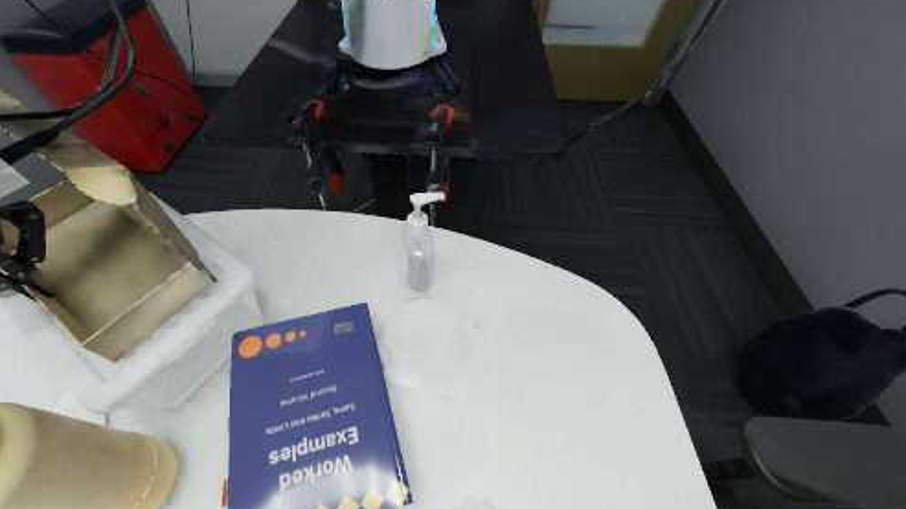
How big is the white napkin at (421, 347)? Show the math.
Actual span: about 13.1 cm
Opposite edges: (407, 385), (440, 302)
Apparent span = sqrt((440 - 407)^2 + (385 - 302)^2) = 89 px
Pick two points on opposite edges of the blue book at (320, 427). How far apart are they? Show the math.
Actual span: about 18.5 cm
Opposite edges: (228, 449), (393, 411)
Apparent span = sqrt((393 - 228)^2 + (449 - 411)^2) = 169 px
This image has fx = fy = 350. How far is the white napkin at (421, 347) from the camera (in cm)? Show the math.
Depth = focal length * actual span / apparent span = 350 * 13.1 / 89 = 51.5 cm
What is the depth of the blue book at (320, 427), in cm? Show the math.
Depth = focal length * actual span / apparent span = 350 * 18.5 / 169 = 38.3 cm
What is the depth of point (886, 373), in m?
0.811
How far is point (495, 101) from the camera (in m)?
0.594
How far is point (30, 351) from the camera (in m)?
0.494
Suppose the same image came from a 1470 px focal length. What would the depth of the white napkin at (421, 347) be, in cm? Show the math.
Depth = focal length * actual span / apparent span = 1470 * 13.1 / 89 = 216.4 cm
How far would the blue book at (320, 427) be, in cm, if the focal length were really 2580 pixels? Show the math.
Depth = focal length * actual span / apparent span = 2580 * 18.5 / 169 = 282.4 cm
